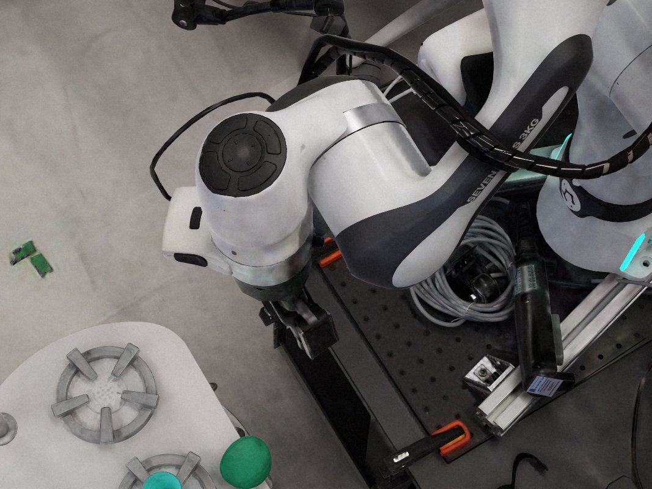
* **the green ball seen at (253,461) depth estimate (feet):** 6.0
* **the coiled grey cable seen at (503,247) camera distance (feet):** 5.6
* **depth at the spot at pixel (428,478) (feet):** 5.3
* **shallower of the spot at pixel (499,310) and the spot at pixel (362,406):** spot at pixel (499,310)
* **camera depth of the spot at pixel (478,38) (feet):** 5.4
